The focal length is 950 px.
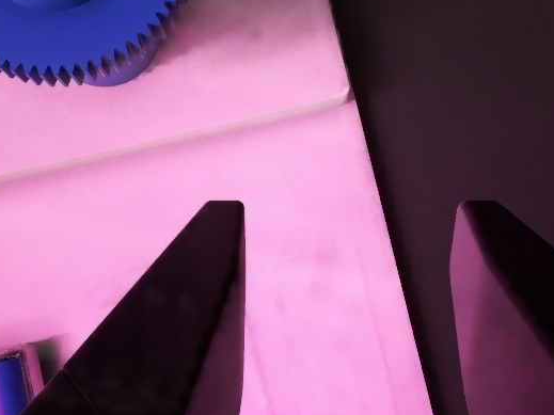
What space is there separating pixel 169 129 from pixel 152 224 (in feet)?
0.10

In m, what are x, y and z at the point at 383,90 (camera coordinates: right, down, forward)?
(0.033, -0.037, 0.296)

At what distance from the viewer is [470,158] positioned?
11.55 inches

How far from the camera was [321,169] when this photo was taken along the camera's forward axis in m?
0.29

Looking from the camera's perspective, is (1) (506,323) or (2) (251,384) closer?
(1) (506,323)

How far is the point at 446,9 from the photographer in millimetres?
299

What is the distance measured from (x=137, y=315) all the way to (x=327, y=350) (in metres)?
0.20

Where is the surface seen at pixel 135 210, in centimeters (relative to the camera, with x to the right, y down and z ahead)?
(-4.3, 0.1, 28.6)

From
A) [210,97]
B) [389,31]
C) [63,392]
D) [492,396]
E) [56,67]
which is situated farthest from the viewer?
[389,31]

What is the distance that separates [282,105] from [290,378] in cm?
8.0

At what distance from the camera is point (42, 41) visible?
0.21m

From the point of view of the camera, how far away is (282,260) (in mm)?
284

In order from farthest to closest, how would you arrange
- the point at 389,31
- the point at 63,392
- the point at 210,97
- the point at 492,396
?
the point at 389,31 > the point at 210,97 > the point at 492,396 > the point at 63,392

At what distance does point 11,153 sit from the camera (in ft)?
0.90

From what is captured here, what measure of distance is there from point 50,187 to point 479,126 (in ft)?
0.44

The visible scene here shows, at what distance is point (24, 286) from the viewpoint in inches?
11.18

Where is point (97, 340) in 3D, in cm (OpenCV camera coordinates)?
(-1.5, 1.1, 7.7)

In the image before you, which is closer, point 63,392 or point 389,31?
point 63,392

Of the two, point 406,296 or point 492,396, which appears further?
point 406,296

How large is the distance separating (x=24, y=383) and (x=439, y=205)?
134 millimetres

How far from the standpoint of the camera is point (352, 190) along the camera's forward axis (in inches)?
11.26

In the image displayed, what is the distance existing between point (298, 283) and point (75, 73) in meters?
0.10

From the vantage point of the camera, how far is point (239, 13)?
27.9cm
